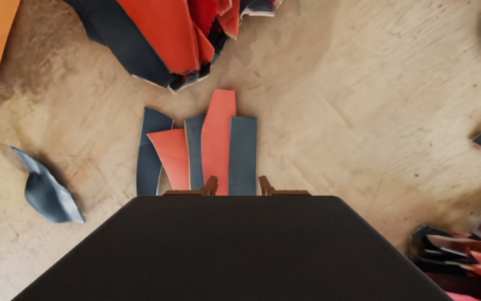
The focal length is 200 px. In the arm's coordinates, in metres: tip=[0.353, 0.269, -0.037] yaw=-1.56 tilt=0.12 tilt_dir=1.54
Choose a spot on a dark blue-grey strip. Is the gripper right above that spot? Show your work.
Dark blue-grey strip: at (237, 160)
Where the gripper would land: (239, 178)
Offset right in the image ≈ -0.002 m
Offset up in the image ≈ 0.020 m
Image right, in the arm's axes = (cos(yaw), sin(yaw)) = (cos(-1.56), sin(-1.56)) = (0.011, -1.000)
Image up, in the arm's axes = (-sin(yaw), cos(yaw)) = (1.000, 0.011)
Move = offset right × image right + offset up × image up = -0.002 × (0.011, -1.000) + 0.020 × (1.000, 0.011) = (0.020, 0.002) m
Target = tip + move = (0.353, 0.269) + (0.020, 0.002) = (0.373, 0.271) m
Length of the move = √(0.020² + 0.002²) = 0.02010 m
Lined up (within 0.02 m)? 0.02010 ≥ 0.02, so no
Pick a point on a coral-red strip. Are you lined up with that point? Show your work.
Coral-red strip: at (215, 153)
Where the gripper would land: (239, 178)
Offset right in the image ≈ -0.025 m
Offset up in the image ≈ 0.027 m
Image right, in the arm's axes = (cos(yaw), sin(yaw)) = (cos(-1.56), sin(-1.56)) = (0.011, -1.000)
Image up, in the arm's axes = (-sin(yaw), cos(yaw)) = (1.000, 0.011)
Move = offset right × image right + offset up × image up = -0.025 × (0.011, -1.000) + 0.027 × (1.000, 0.011) = (0.027, 0.025) m
Target = tip + move = (0.353, 0.269) + (0.027, 0.025) = (0.380, 0.294) m
Length of the move = √(0.027² + 0.025²) = 0.037 m
Lined up (within 0.02 m)? 0.037 ≥ 0.02, so no
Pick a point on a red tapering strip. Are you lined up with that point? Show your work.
Red tapering strip: at (166, 142)
Where the gripper would land: (239, 178)
Offset right in the image ≈ -0.073 m
Offset up in the image ≈ 0.040 m
Image right, in the arm's axes = (cos(yaw), sin(yaw)) = (cos(-1.56), sin(-1.56)) = (0.011, -1.000)
Image up, in the arm's axes = (-sin(yaw), cos(yaw)) = (1.000, 0.011)
Move = offset right × image right + offset up × image up = -0.073 × (0.011, -1.000) + 0.040 × (1.000, 0.011) = (0.039, 0.073) m
Target = tip + move = (0.353, 0.269) + (0.039, 0.073) = (0.392, 0.342) m
Length of the move = √(0.039² + 0.073²) = 0.083 m
Lined up (within 0.02 m)? 0.083 ≥ 0.02, so no
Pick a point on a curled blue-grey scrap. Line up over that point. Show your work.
Curled blue-grey scrap: at (42, 192)
Where the gripper would land: (239, 178)
Offset right in the image ≈ -0.245 m
Offset up in the image ≈ -0.029 m
Image right, in the arm's axes = (cos(yaw), sin(yaw)) = (cos(-1.56), sin(-1.56)) = (0.011, -1.000)
Image up, in the arm's axes = (-sin(yaw), cos(yaw)) = (1.000, 0.011)
Move = offset right × image right + offset up × image up = -0.245 × (0.011, -1.000) + (-0.029) × (1.000, 0.011) = (-0.032, 0.245) m
Target = tip + move = (0.353, 0.269) + (-0.032, 0.245) = (0.321, 0.514) m
Length of the move = √((-0.032)² + 0.245²) = 0.247 m
Lined up before moving (within 0.02 m)? 0.247 ≥ 0.02, so no
